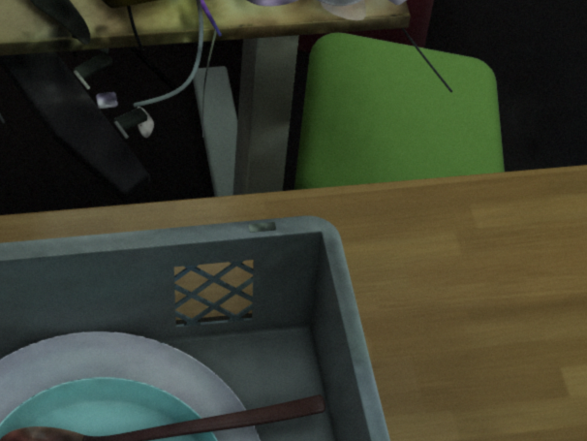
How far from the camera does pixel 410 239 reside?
4.265ft

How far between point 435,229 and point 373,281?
0.261 feet

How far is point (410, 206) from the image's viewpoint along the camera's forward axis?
4.339 feet

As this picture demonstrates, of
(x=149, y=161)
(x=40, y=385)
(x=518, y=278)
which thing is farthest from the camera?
(x=149, y=161)

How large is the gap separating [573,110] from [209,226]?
143.1 cm

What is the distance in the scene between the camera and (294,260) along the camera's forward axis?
3.812 feet

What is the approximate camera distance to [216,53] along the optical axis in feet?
8.166

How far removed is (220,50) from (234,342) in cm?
133.5

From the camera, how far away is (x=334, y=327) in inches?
44.24

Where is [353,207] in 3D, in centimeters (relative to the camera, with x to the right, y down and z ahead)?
(5.1, -1.1, 131.7)

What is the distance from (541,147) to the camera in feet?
7.902

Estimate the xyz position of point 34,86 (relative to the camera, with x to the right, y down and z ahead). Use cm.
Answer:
(-24.6, -12.7, 144.7)

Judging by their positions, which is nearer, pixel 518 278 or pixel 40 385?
pixel 40 385

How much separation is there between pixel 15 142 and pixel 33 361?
1208 millimetres

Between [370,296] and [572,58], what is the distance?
1.374 meters

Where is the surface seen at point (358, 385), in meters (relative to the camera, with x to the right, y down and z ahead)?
(0.045, 0.113, 1.059)

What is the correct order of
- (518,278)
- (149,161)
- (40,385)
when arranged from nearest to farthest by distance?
(40,385), (518,278), (149,161)

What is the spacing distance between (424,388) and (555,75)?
1.390m

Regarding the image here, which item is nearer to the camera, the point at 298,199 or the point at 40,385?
the point at 40,385

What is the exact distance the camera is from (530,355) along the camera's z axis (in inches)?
48.61

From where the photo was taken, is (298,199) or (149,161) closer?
(298,199)

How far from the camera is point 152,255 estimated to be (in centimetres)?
112.8

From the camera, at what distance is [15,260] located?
3.627 ft
